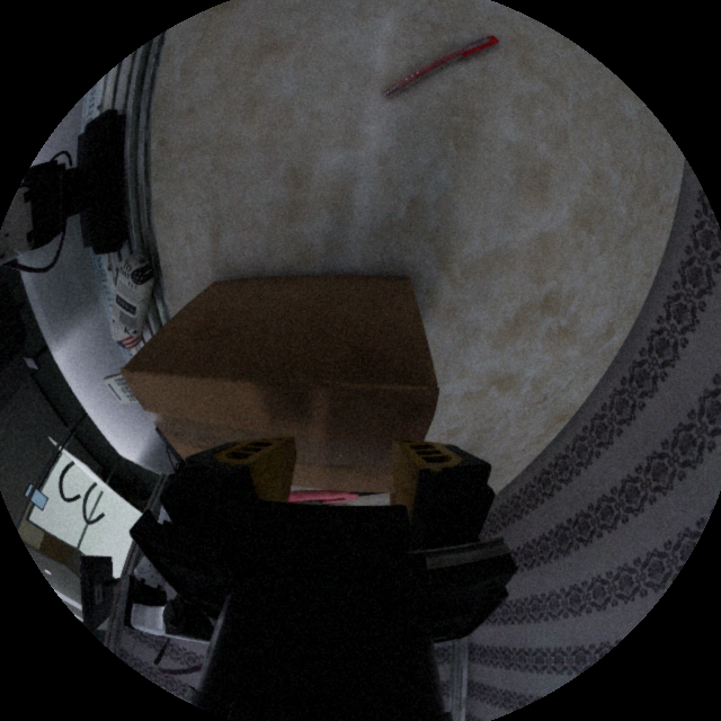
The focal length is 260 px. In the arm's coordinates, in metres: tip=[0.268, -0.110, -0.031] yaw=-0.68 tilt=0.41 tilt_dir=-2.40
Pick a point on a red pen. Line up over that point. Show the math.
Red pen: at (388, 91)
Spot straight below the gripper: (346, 425)
Offset right in the picture ~ 0.023 m
Offset up in the picture ~ 0.220 m
Picture right, in the arm's axes = (cos(yaw), sin(yaw)) = (cos(-0.68), sin(-0.68)) = (0.778, -0.629)
Picture up, in the arm's axes = (-sin(yaw), cos(yaw)) = (0.629, 0.778)
Move = offset right * picture right + offset up * picture up = 0.023 * (0.778, -0.629) + 0.220 * (0.629, 0.778) = (0.156, 0.157) m
New position = tip + move = (0.268, -0.110) + (0.156, 0.157) = (0.424, 0.047) m
Distance to move = sqrt(0.156**2 + 0.157**2) = 0.221 m
Lined up to begin with (within 0.02 m)? 0.221 >= 0.02, so no
